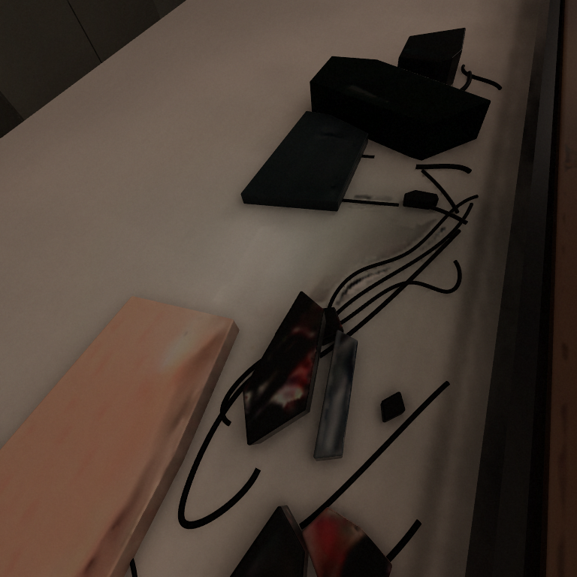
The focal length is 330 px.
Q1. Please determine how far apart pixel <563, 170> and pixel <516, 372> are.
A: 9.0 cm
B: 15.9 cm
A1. B: 15.9 cm

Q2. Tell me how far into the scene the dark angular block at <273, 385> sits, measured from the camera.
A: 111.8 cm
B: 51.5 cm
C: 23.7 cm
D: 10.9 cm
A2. C: 23.7 cm

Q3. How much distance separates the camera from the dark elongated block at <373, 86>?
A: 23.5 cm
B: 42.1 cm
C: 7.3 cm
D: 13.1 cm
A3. B: 42.1 cm

